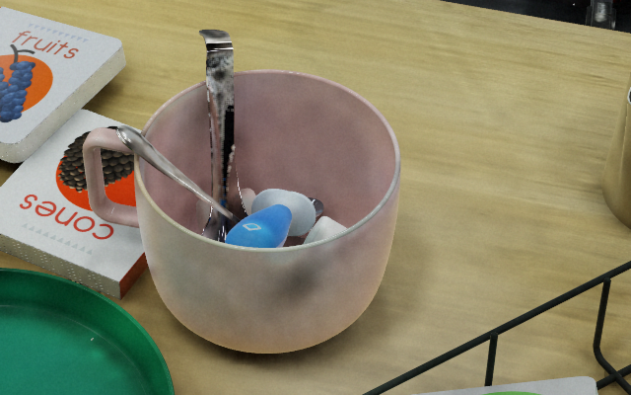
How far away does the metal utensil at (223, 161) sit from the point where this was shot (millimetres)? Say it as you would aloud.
Nine hundred seventy-nine millimetres.
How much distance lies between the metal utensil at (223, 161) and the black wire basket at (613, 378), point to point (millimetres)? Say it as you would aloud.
Two hundred seventeen millimetres.
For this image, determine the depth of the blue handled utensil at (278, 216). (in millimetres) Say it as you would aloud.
Nine hundred thirty-nine millimetres.
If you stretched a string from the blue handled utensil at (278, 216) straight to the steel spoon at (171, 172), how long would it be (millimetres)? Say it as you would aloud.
Fifty-five millimetres.
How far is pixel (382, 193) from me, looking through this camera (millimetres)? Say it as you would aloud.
Nine hundred eighty-one millimetres.
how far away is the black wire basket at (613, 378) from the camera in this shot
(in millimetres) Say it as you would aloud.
Nine hundred fifty-three millimetres.
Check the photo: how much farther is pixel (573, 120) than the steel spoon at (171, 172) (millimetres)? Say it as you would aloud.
One hundred fifty-one millimetres.
